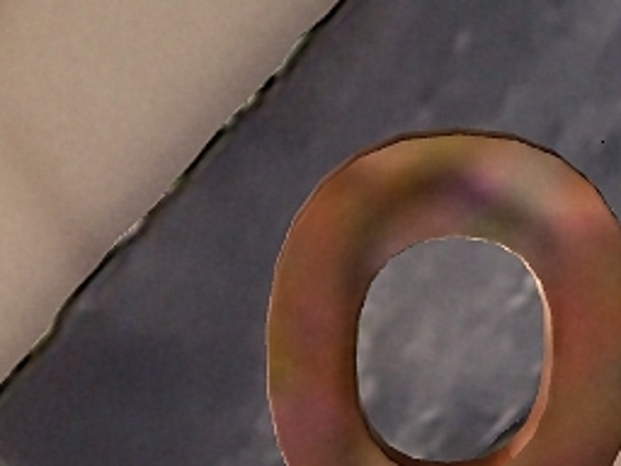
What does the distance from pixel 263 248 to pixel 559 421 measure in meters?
0.097

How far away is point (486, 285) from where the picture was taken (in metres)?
0.161

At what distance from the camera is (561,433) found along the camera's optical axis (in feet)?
0.213

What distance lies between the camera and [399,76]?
155 millimetres

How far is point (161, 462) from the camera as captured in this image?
16.6cm

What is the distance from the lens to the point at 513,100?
15.6cm

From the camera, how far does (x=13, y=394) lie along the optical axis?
164 millimetres

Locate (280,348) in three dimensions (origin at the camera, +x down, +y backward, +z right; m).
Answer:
(0.006, -0.064, -0.002)

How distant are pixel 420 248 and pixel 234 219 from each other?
0.081 ft

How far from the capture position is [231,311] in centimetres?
16.2

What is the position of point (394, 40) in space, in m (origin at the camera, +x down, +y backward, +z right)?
(-0.024, -0.154, 0.010)

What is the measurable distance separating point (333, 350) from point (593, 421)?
0.047 ft

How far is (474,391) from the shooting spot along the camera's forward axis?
164 millimetres

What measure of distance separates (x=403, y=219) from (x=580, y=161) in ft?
0.330

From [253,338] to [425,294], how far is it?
0.93 inches

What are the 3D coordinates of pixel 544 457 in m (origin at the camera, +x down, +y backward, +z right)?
(0.012, -0.065, 0.013)

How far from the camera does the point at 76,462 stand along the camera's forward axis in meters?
0.166
